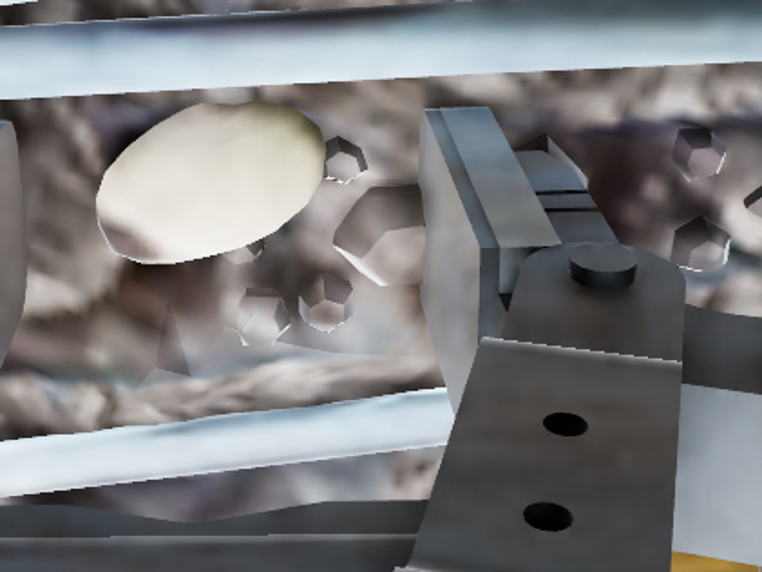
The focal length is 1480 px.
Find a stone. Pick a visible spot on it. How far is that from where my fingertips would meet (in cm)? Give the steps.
Where the fingertips would meet: pixel (216, 217), depth: about 15.4 cm
Stone: pixel (214, 190), depth: about 14.9 cm
Ahead = object depth - fingertip depth = 14.9 - 15.4 = -0.5 cm
Right of the fingertips: about 0.0 cm
Down from the fingertips: about -0.3 cm
Straight-line distance = sqrt(ahead^2 + right^2 + down^2) = sqrt((-0.5)^2 + 0.0^2 + (-0.3)^2) = 0.6 cm
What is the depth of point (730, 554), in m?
0.108
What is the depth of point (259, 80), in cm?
14.6
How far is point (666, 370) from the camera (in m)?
0.088
